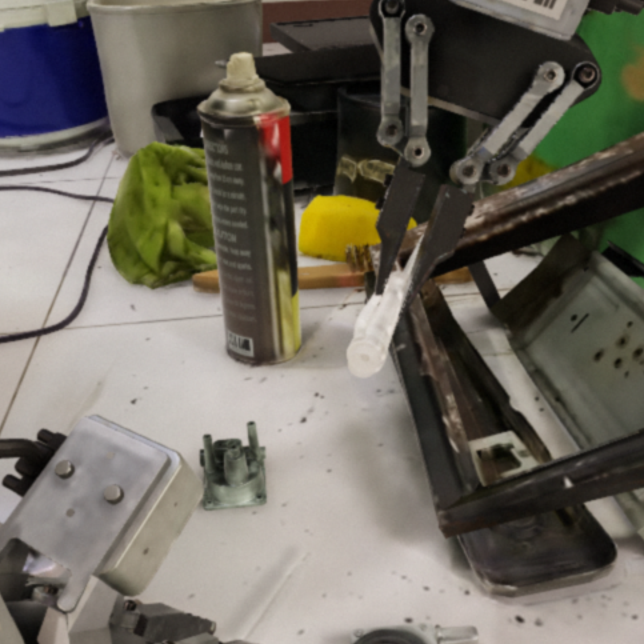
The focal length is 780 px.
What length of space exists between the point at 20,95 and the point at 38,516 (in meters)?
0.99

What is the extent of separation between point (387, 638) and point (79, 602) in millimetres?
208

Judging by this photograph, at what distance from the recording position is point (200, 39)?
0.99 meters

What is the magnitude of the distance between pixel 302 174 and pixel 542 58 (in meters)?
0.65

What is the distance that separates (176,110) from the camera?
102.8cm

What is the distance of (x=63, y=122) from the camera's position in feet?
3.71

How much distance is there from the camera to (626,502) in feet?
1.49

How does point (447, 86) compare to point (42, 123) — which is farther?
point (42, 123)

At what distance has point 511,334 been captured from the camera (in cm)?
65.5

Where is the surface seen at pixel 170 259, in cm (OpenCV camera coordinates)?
(-14.6, -6.0, 75.4)

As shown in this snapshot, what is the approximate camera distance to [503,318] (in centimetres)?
65.6

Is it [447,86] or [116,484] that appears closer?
[116,484]

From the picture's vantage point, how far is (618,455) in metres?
0.41

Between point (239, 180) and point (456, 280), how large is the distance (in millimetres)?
264

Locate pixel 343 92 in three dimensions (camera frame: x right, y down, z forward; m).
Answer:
(0.022, -0.240, 0.817)

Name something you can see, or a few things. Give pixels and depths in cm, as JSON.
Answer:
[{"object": "black power cord", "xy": [76, 311], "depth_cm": 71.4}, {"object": "blue rice cooker", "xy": [3, 44], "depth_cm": 105.6}, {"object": "spray can", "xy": [270, 326], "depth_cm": 61.3}]

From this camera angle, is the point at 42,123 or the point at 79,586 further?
the point at 42,123

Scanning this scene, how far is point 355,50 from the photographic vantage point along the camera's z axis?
2.647 ft
